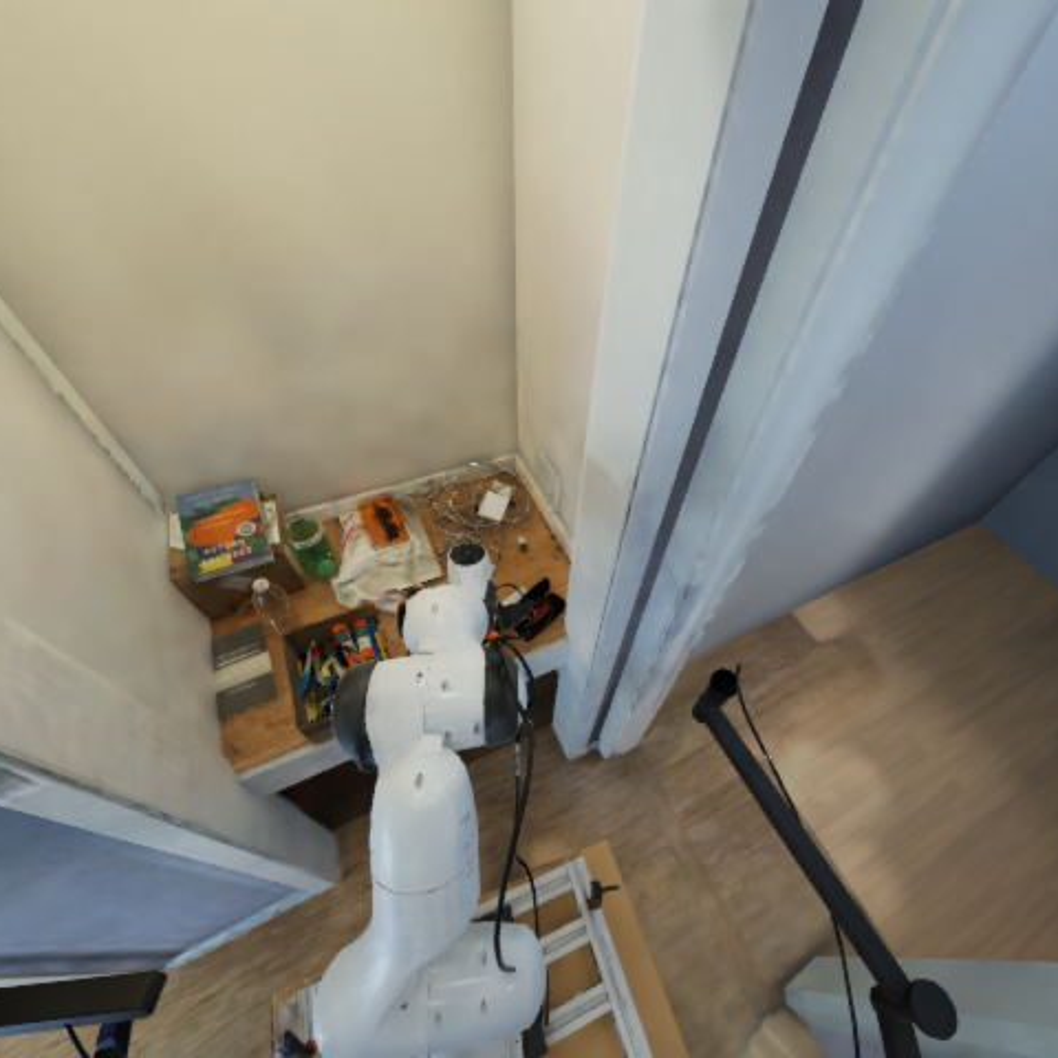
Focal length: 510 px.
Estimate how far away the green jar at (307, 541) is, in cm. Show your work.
True span: about 17.2 cm
Edge pixels: (296, 518), (327, 579)
Span in the image = sqrt((327 - 296)^2 + (579 - 518)^2) = 68 px
Distance = focal length * true span / span in the image = 510 * 17.2 / 68 = 129.0 cm
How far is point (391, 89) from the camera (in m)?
0.857
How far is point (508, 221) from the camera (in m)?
1.098
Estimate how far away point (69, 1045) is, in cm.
126.2
